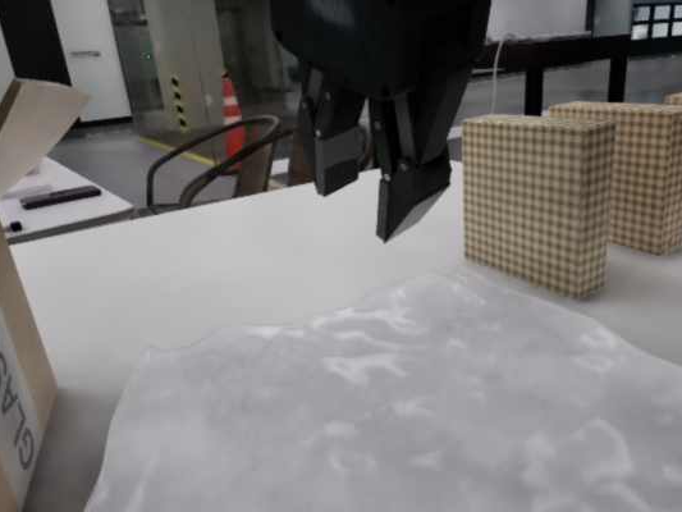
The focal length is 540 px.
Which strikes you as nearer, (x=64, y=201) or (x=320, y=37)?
(x=320, y=37)

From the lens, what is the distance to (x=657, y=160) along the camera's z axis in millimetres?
355

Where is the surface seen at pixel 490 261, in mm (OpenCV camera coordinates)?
(106, 4, 380)

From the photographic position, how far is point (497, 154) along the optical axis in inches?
13.72

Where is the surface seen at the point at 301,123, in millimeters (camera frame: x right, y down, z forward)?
(-21, -71, 292)

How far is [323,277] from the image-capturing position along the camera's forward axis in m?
0.400

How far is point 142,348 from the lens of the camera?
323 mm

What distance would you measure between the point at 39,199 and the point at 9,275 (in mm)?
1070

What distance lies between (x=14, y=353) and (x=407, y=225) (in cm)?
18.8

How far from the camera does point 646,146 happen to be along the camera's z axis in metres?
0.359

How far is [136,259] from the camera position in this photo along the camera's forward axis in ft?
1.572

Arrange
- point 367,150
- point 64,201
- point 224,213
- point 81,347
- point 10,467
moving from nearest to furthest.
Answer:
point 10,467
point 81,347
point 224,213
point 64,201
point 367,150

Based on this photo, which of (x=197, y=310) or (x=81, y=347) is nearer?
(x=81, y=347)

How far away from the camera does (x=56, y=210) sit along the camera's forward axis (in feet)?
3.745

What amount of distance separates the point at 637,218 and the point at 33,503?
0.388m

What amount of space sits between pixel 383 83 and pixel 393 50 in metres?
0.015

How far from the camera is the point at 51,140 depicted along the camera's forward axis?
9.17 inches
